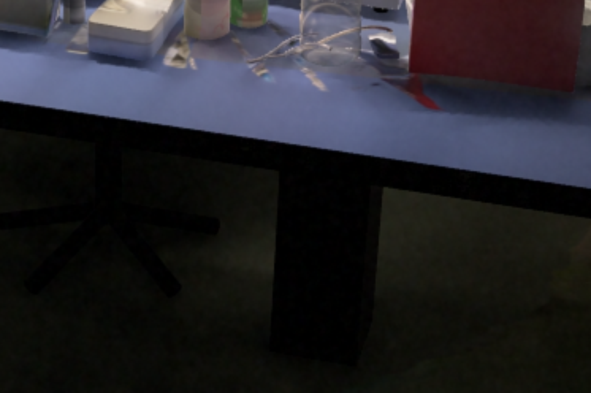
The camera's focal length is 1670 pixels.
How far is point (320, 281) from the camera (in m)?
2.581
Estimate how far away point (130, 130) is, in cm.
170.4
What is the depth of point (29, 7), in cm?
182.4
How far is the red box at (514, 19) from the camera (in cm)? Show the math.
True size ~ 17.4 cm
Opposite edges: (412, 8), (581, 27)
Size in pixels = sqrt((581 - 412)**2 + (27 - 8)**2) = 170 px
Depth = focal length * true size / size in pixels = 1670 * 17.4 / 170 = 170.9 cm
